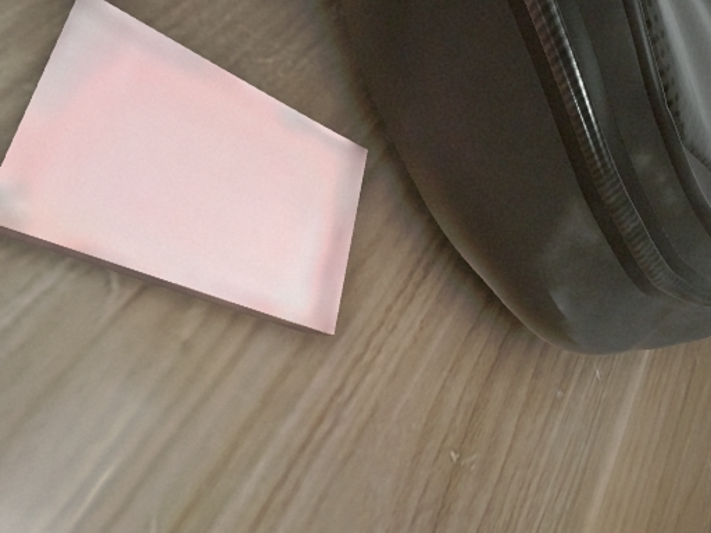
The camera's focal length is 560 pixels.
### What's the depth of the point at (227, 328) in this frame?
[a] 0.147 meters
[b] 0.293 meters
[a] 0.147 meters

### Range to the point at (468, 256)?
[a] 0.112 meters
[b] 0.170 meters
[b] 0.170 meters

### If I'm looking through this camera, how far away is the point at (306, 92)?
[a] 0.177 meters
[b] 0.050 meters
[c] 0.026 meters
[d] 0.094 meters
[a] 0.177 meters

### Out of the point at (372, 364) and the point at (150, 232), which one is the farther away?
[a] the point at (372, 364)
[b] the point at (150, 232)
[a] the point at (372, 364)

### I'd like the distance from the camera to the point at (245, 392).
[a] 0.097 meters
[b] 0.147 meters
[b] 0.147 meters

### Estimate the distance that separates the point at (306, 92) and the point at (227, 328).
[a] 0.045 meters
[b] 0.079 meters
[b] 0.079 meters

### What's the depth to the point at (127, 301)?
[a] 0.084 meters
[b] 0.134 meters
[b] 0.134 meters

